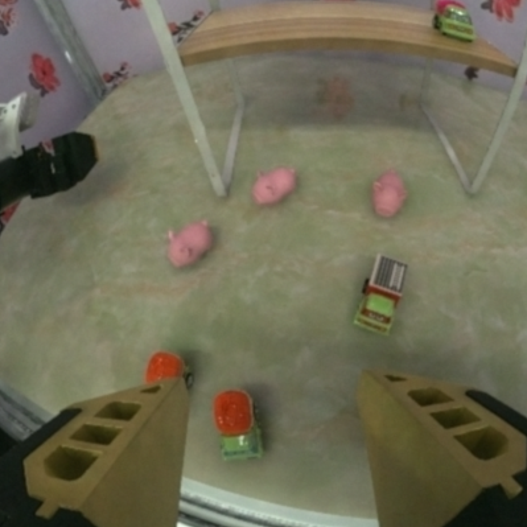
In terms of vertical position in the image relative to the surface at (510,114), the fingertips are further down.
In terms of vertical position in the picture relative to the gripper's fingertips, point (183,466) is further down.
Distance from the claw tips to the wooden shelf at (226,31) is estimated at 277 millimetres.
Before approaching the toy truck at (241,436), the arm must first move 15 millimetres to the left and 93 millimetres down.
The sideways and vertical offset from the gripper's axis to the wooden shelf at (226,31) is 32 millimetres to the left and 185 millimetres up.
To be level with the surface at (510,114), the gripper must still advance 148 millimetres.
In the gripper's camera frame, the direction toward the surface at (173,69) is up.
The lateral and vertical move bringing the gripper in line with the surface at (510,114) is 217 millimetres to the right and 138 millimetres up.
